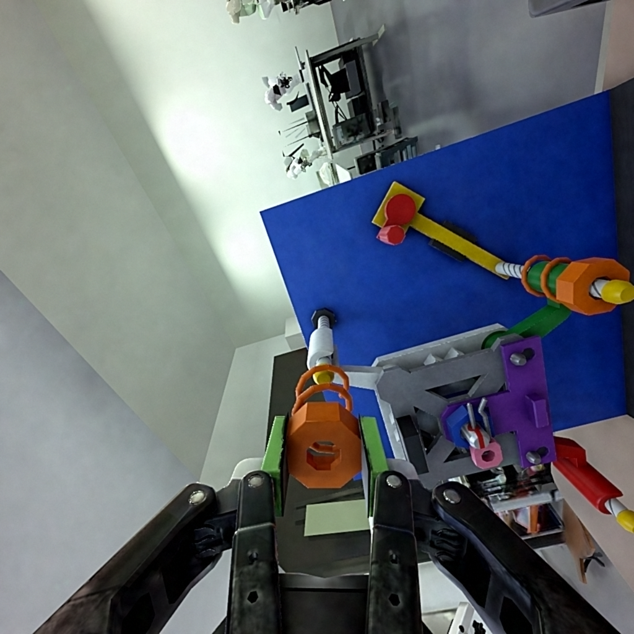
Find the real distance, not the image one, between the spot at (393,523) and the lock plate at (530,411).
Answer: 23 cm
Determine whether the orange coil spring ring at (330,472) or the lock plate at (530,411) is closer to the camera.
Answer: the orange coil spring ring
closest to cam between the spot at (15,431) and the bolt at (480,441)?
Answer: the bolt at (480,441)
